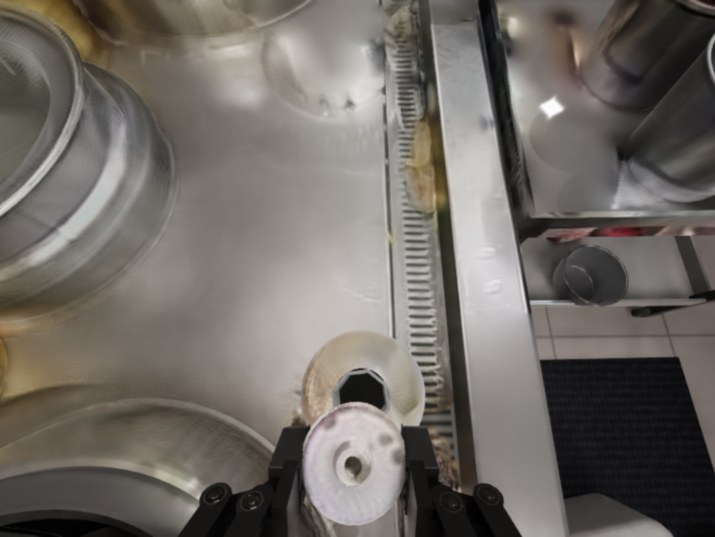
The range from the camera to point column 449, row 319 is 0.415 meters.
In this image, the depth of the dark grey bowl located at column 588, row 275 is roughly 0.948 meters.
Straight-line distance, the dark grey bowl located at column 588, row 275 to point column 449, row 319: 0.780 meters.
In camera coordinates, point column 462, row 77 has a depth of 0.477 meters.
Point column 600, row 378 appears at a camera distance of 1.050 meters.
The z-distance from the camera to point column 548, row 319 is 1.124 meters.
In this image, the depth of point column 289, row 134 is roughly 0.534 meters.
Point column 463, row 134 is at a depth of 0.445 meters.
